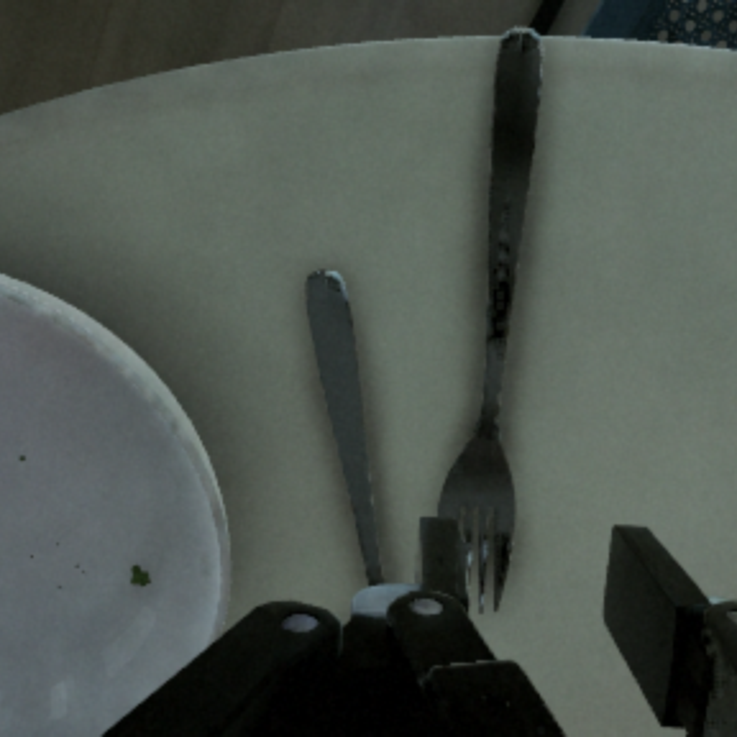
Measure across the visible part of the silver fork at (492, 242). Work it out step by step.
Real size: about 15.5 cm
Edges: (477, 506), (505, 33)
Size in the image = sqrt((505 - 477)^2 + (506 - 33)^2) = 474 px
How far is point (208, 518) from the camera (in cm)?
25.5
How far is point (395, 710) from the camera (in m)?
0.12
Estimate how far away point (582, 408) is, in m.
0.28
